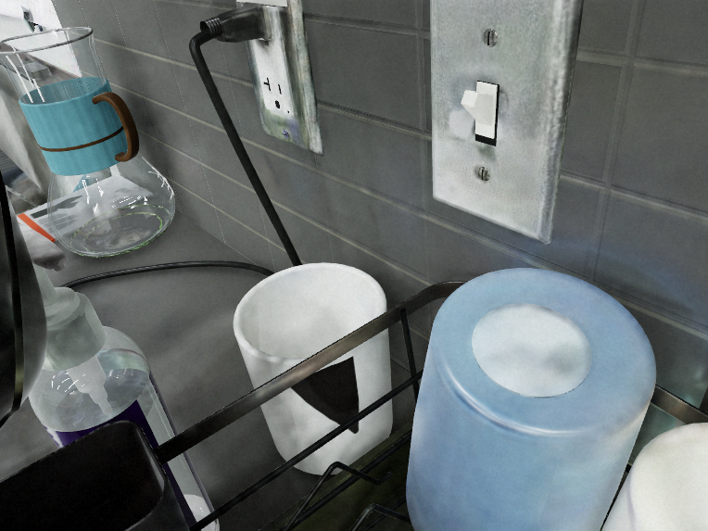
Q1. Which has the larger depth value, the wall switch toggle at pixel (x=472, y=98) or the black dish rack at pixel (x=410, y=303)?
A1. the black dish rack

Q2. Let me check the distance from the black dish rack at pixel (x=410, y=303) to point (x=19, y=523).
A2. about 18.3 centimeters

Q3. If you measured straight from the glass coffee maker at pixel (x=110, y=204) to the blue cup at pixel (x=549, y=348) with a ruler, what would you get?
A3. about 48.9 centimeters

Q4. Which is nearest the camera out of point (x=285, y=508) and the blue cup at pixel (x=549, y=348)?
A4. the blue cup at pixel (x=549, y=348)

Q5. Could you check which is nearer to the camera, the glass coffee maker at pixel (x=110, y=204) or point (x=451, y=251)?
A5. point (x=451, y=251)

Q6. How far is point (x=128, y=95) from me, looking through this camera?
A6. about 59.2 centimeters

